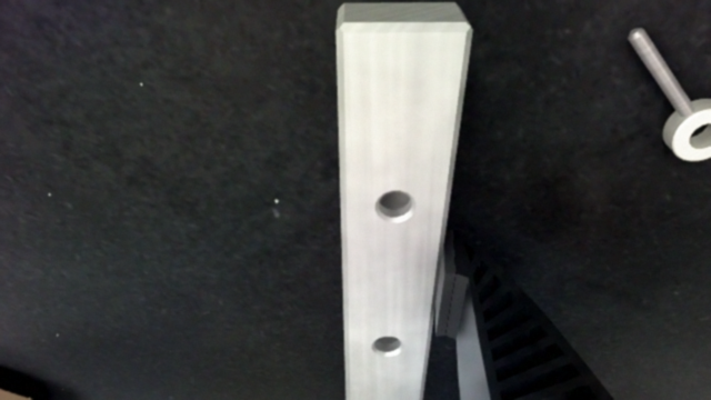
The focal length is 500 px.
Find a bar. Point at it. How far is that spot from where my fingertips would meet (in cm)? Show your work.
Where the fingertips would meet: at (423, 260), depth ≈ 10.0 cm
Bar: at (383, 257), depth ≈ 8.9 cm
Forward = object depth - fingertip depth = 8.9 - 10.0 = -1.1 cm
Right of the fingertips ≈ -0.9 cm
Down from the fingertips ≈ -0.2 cm
Straight-line distance = √(forward² + right² + down²) = √((-1.1)² + (-0.9)² + (-0.2)²) = 1.4 cm
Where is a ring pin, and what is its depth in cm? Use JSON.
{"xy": [681, 118], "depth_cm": 10.8}
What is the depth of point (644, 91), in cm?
10.8
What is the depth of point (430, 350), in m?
0.164
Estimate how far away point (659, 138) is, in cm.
11.5
